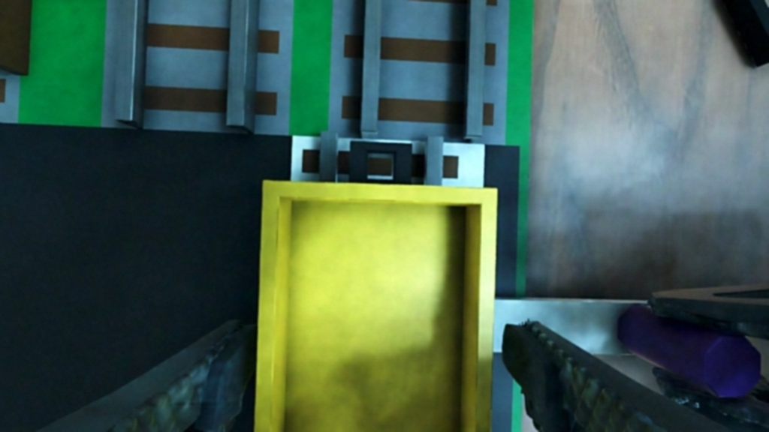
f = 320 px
Tell me the along-axis distance from the gripper's tips to point 143,305. Measure in cm. 2.7
Tell me the along-axis distance from the gripper's tips to point 236,173. Measure in cm. 4.9
Tell me the along-axis distance from the gripper's tips to point 740,142. Measure in cm. 6.4
